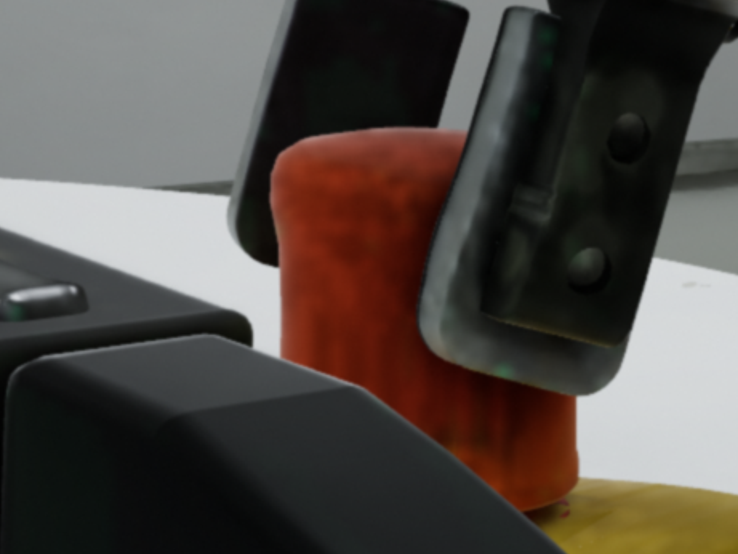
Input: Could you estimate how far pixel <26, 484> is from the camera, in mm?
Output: roughly 138 millimeters
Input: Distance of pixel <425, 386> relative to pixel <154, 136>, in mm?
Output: roughly 1705 millimeters
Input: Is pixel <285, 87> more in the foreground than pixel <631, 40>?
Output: no
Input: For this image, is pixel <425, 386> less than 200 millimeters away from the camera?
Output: no
